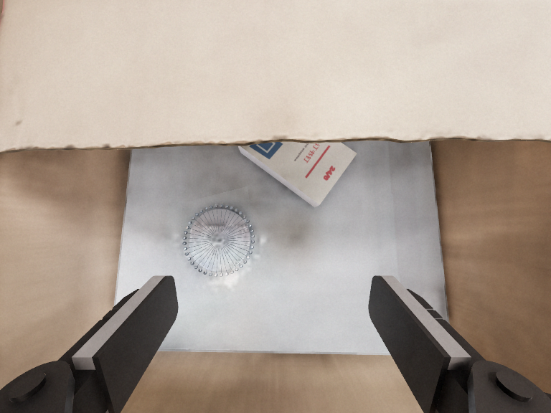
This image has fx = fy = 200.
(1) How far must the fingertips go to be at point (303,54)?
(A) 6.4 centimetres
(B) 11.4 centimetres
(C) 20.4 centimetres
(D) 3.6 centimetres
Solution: (B)
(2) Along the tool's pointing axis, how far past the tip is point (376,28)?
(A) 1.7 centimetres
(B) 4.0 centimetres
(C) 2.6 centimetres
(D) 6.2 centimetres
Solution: (B)
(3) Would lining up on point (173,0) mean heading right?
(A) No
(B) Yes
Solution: (A)
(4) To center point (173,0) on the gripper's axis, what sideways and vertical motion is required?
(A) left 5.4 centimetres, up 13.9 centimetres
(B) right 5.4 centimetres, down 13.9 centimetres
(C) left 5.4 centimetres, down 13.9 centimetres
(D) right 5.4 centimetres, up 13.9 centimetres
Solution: (A)
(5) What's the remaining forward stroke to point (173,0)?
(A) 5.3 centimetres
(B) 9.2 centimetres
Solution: (A)
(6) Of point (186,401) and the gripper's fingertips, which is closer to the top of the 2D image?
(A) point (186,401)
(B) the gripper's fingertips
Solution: (B)
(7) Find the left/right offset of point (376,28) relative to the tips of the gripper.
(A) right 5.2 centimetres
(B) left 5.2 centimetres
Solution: (A)
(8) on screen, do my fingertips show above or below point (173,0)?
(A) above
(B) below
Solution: (B)
